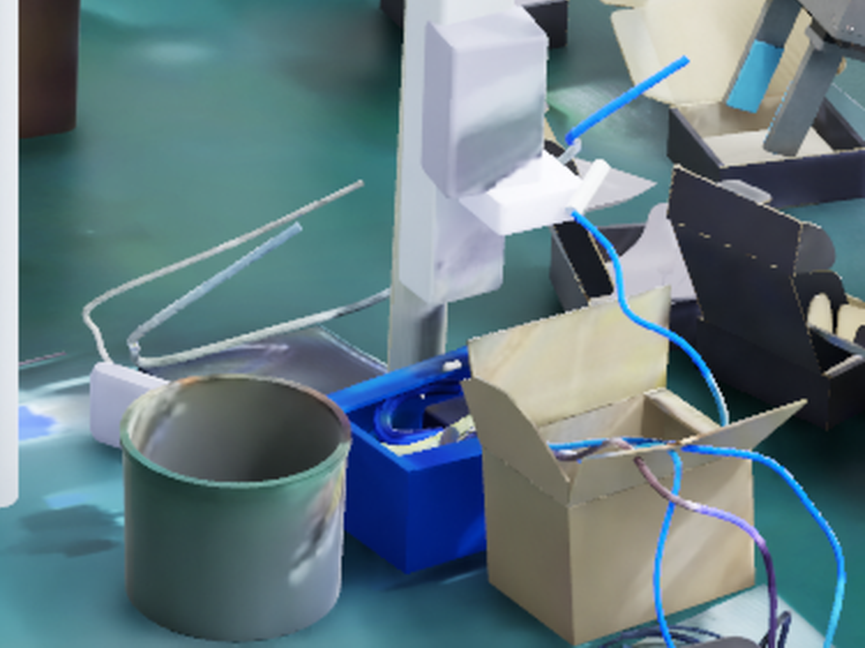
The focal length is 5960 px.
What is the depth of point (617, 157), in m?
3.830
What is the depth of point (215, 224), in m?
3.742
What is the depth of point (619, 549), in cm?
328.0
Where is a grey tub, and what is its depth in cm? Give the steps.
Location: (234, 496)
Endpoints: (125, 508), (343, 508)
Span in the image = 343 - 125 = 218 px
Physical span ≈ 12.0 cm
Depth = focal length × physical span / span in the image = 5960 × 12.0 / 218 = 328.1 cm
